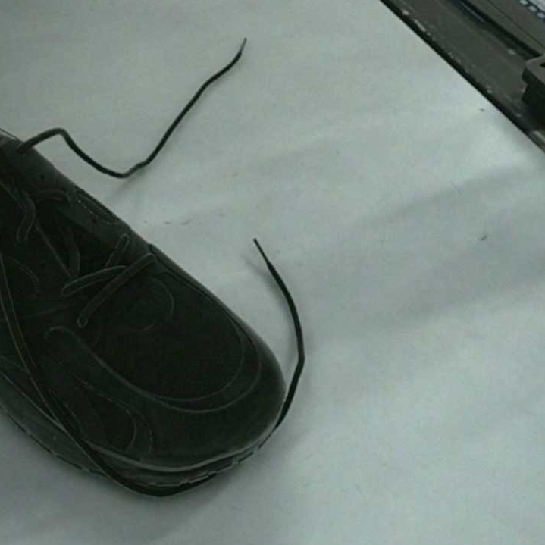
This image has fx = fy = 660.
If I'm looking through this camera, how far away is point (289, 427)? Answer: 346 millimeters
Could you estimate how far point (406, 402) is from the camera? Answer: 358 millimeters
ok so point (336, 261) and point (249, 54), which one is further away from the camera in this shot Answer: point (249, 54)
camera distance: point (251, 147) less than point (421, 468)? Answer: nope
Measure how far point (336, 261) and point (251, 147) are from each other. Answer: 119 millimeters
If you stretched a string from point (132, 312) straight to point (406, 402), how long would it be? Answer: 158 millimeters
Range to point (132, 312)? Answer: 301 millimeters
